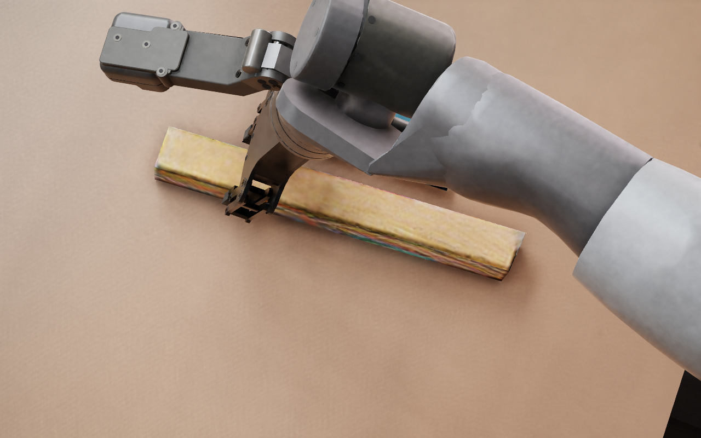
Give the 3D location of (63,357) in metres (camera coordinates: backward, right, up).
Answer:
(-1.052, -0.199, -0.096)

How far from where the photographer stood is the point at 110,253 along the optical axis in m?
1.076

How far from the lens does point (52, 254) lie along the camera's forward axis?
1.071 meters

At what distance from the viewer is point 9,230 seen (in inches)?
42.25

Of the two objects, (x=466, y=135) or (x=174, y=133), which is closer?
(x=466, y=135)

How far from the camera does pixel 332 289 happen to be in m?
1.085

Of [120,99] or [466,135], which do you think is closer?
[466,135]

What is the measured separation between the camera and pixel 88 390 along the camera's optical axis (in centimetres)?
104.7

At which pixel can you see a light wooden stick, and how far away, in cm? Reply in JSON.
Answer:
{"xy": [413, 217], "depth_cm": 107.6}

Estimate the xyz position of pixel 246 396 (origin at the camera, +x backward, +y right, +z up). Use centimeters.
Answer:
(-105.7, -7.2, -12.4)

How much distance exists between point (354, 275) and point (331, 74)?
0.295m

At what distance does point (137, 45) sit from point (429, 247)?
0.269 meters

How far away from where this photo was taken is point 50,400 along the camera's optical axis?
1.042 metres

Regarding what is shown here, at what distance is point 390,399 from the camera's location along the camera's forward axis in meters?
1.067

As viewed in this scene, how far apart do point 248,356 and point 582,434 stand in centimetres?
24.3

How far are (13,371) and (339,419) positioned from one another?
0.228 metres

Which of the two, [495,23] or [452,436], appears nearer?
[452,436]

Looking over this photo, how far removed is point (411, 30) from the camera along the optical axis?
2.706ft
